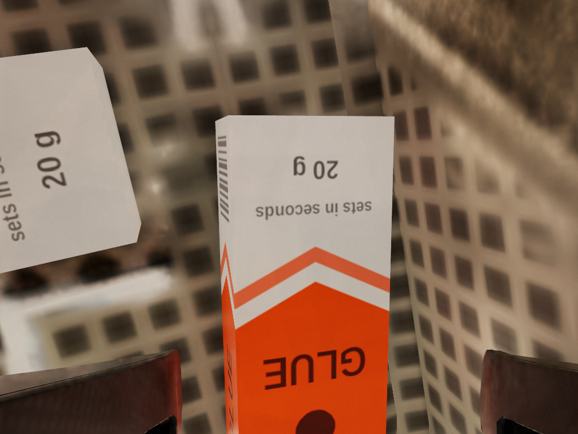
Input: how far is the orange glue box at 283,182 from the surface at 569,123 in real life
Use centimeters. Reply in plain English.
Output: The surface at 569,123 and the orange glue box at 283,182 sit about 5.3 cm from each other.
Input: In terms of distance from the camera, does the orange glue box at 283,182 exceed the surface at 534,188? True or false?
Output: True.
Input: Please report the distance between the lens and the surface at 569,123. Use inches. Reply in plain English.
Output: The distance between the lens and the surface at 569,123 is 2.5 in.
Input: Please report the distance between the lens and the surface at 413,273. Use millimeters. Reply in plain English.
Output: The depth of the surface at 413,273 is 126 mm.
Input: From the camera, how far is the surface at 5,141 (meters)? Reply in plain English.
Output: The distance from the camera to the surface at 5,141 is 0.080 m.
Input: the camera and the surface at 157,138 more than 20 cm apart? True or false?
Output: False.
